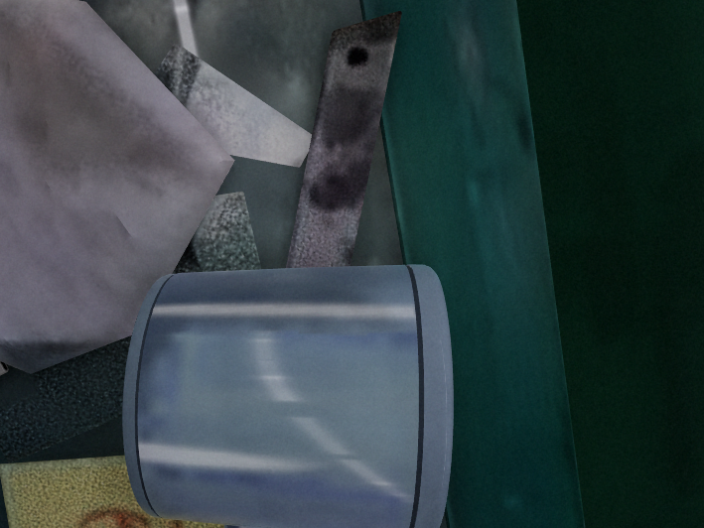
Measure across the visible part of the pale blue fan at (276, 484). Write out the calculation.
Actual size ~ 5.8 cm
Endpoints: (131, 484), (448, 484)
Size in the image = 448 - 131 = 317 px
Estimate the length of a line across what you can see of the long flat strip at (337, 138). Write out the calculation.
Actual size ~ 1.7 cm
Endpoints: (311, 133), (375, 145)
Size in the image = sqrt((375 - 311)**2 + (145 - 133)**2) = 65 px
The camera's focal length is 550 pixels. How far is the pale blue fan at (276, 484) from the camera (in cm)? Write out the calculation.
Distance = focal length * actual size / size in the image = 550 * 5.8 / 317 = 10.1 cm
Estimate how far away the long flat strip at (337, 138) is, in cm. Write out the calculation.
Distance = focal length * actual size / size in the image = 550 * 1.7 / 65 = 14.4 cm
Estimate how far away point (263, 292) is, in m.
0.11
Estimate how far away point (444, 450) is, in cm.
9.4
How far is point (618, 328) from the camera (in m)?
0.17
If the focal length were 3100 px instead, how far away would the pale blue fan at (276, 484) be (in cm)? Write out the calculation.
Distance = focal length * actual size / size in the image = 3100 * 5.8 / 317 = 56.7 cm
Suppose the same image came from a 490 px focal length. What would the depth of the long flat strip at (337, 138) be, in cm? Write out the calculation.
Distance = focal length * actual size / size in the image = 490 * 1.7 / 65 = 12.8 cm
